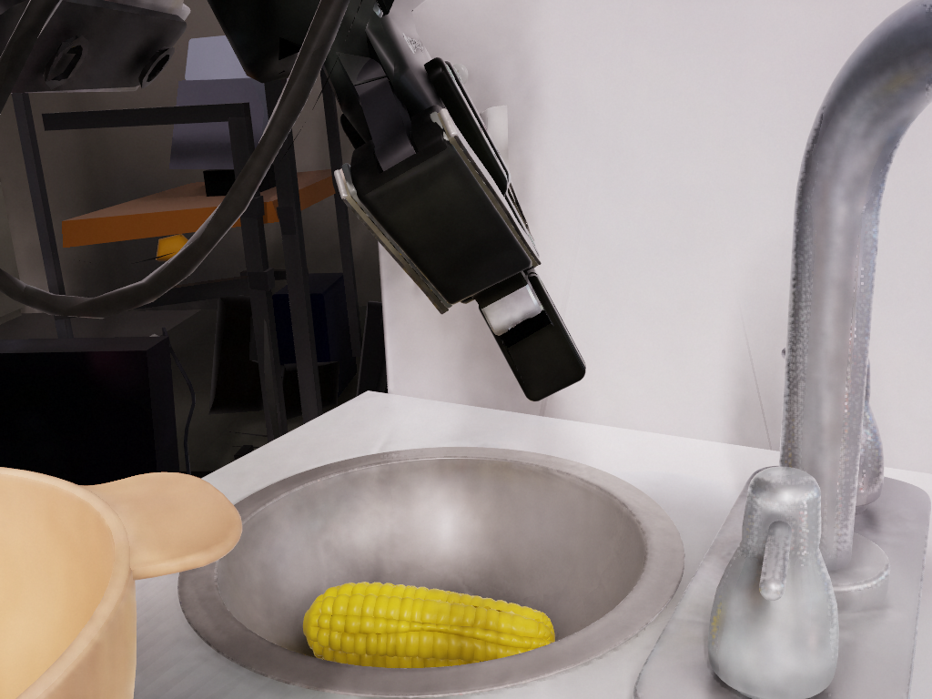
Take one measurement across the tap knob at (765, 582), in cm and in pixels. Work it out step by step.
Actual size: about 2.3 cm
Endpoints: (719, 582), (831, 582)
Apparent size = 831 - 719 = 112 px
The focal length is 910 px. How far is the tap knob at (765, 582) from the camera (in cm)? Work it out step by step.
Distance = focal length * actual size / apparent size = 910 * 2.3 / 112 = 18.7 cm
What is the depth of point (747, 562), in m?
0.196
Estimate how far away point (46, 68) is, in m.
0.245
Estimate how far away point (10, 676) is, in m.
0.175
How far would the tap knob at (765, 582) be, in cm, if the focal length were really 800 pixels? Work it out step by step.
Distance = focal length * actual size / apparent size = 800 * 2.3 / 112 = 16.4 cm
